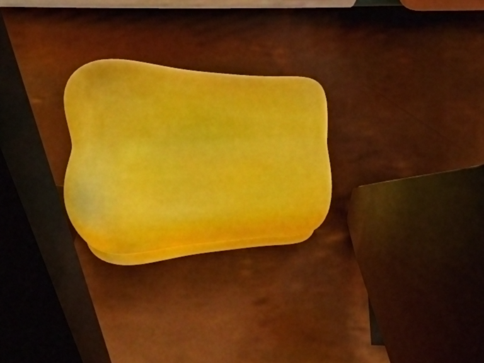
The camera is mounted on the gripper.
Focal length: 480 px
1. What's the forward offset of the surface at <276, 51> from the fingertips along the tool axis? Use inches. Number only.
1.5
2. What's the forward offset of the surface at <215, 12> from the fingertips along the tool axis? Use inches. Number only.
1.8
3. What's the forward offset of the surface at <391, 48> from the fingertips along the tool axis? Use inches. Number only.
1.5
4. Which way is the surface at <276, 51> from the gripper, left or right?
right
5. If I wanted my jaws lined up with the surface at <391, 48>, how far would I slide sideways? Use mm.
right 52
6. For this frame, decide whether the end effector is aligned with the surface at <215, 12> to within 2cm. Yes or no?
no
